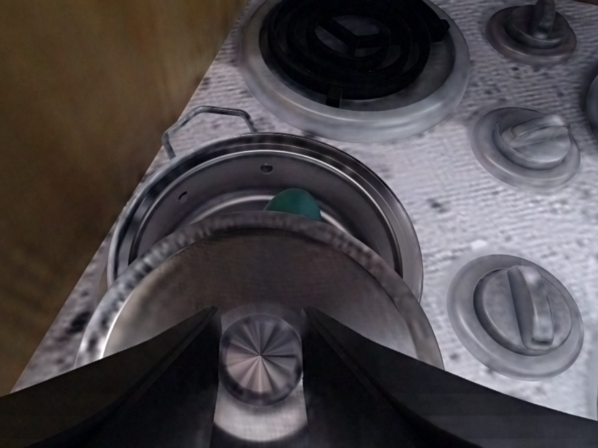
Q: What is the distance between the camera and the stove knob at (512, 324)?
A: 180 mm.
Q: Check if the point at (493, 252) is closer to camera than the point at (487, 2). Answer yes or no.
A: Yes.
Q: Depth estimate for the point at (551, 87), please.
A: 269 mm.
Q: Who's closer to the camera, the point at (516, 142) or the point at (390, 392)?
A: The point at (390, 392).
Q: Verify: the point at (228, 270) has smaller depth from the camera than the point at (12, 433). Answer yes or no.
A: No.
